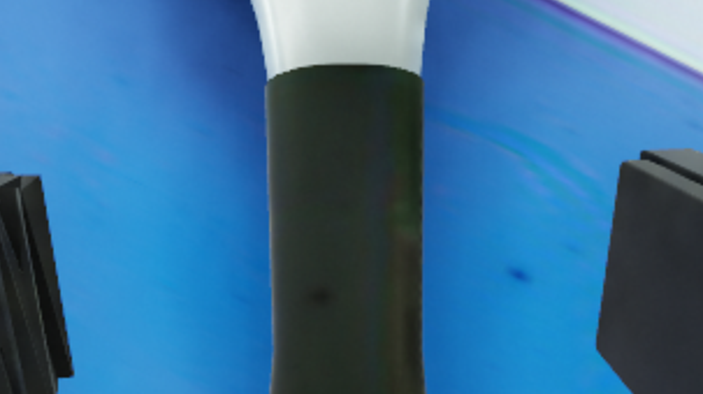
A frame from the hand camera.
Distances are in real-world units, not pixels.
**Question:** How distant is the spot at pixel [363, 230] from the spot at pixel [59, 193]? Reply in plain English.
**Answer:** Best guess: 72 mm.

**Question:** Can you tell how far the spot at pixel [520, 339] is from the camera? Reply in plain English.
**Answer:** It's 136 mm away.

**Question:** Need the closer of the spot at pixel [363, 230] and the spot at pixel [158, 137] to the camera. Reply in plain English.
**Answer:** Pretty sure it's the spot at pixel [363, 230].

**Question:** How far is the spot at pixel [59, 193] from where the picture was taken? Reply in plain English.
**Answer:** 135 mm, roughly.

**Question:** Between the spot at pixel [581, 56] and the spot at pixel [520, 339], how far is it? Reply in plain English.
**Answer:** They're about 61 mm apart.

**Question:** Looking at this photo, what's the depth of the spot at pixel [581, 56]? Reply in plain English.
**Answer:** Depth: 141 mm.

